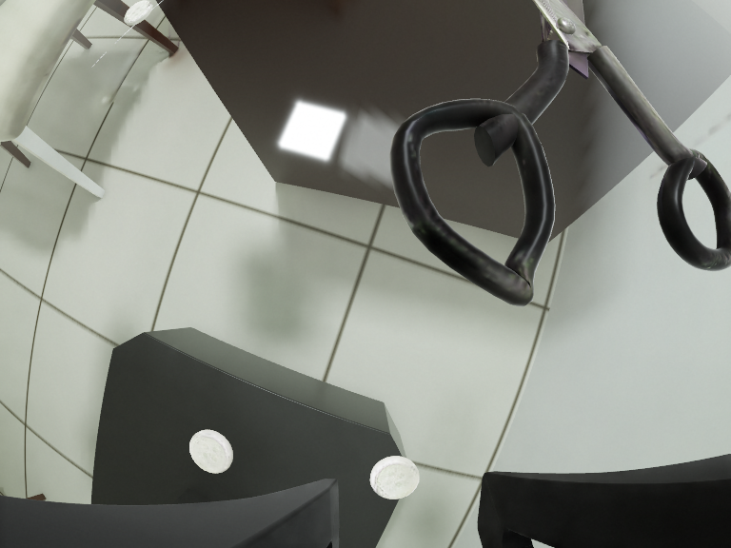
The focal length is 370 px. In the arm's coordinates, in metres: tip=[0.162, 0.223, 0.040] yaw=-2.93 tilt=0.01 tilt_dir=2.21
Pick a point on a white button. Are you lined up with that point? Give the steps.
White button: pixel (137, 9)
Spot straight below the gripper: (405, 483)
Error right in the image ≈ -0.088 m
Error up in the image ≈ 0.140 m
Image right, in the arm's axes = (cos(yaw), sin(yaw)) = (cos(-2.93), sin(-2.93)) = (-0.978, -0.210)
Image up, in the arm's axes = (-sin(yaw), cos(yaw)) = (0.210, -0.978)
Move = error right · image right + error up · image up = -0.088 · (-0.978, -0.210) + 0.140 · (0.210, -0.978) = (0.115, -0.118) m
New position = tip + move = (0.162, 0.223) + (0.115, -0.118) = (0.277, 0.105) m
Length of the move = √(0.115² + (-0.118)²) = 0.165 m
Lined up (within 0.02 m)? 0.165 ≥ 0.02, so no
